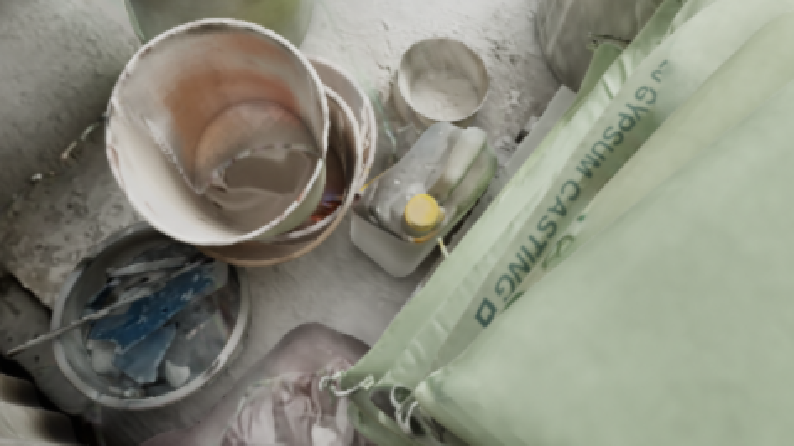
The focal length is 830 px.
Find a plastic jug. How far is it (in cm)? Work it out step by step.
Location: (437, 155)
Opposite edges: (394, 166), (457, 222)
Apparent span = sqrt((457 - 394)^2 + (222 - 166)^2) = 84 px
Real span: about 11.8 cm
Depth = focal length * real span / apparent span = 830 * 11.8 / 84 = 116.6 cm
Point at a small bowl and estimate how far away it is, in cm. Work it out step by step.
Location: (445, 77)
Opposite edges: (397, 82), (490, 82)
Apparent span = 490 - 397 = 93 px
Real span: about 15.7 cm
Depth = focal length * real span / apparent span = 830 * 15.7 / 93 = 140.1 cm
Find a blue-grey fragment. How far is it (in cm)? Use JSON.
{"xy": [143, 366], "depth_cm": 115.1}
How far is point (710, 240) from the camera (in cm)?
64.7
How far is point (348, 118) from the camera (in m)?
1.105
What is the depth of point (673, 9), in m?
0.967
